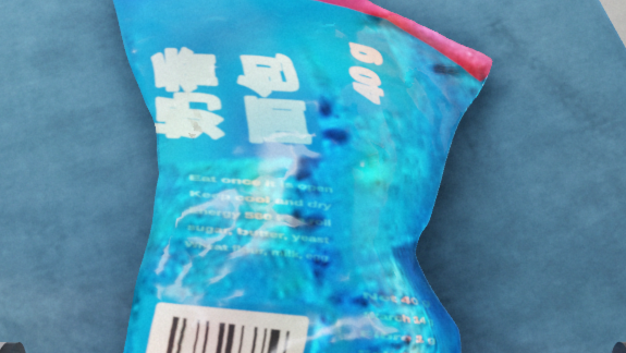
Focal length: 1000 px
The blue snack bag @ (236, 297) or the point at (569, 333): which one is farther away from the camera? Reply in plain English. Answer: The point at (569, 333) sits farther back.
Determine the distance from the blue snack bag @ (236, 297) to the point at (470, 121). Reply in plain English. Answer: 4.5 inches or so.
Please tell me the depth of the point at (351, 241) as seen from the camera. Reply in plain English. Answer: Roughly 10.5 inches.
Compute the depth of the point at (470, 121) in camera coordinates. Reply in plain English. Answer: 13.2 inches or so.
From where this photo was taken, how far away is the point at (273, 37)? Reply in plain English. Answer: I'd say 12.1 inches.
What's nearer the camera in this picture, the point at (580, 53) or the point at (241, 220)? Reply in plain English. Answer: The point at (241, 220) is the nearer one.
Q: distance between the point at (351, 241) and the point at (580, 53)? Reply in plain English. Answer: About 5.0 inches apart.
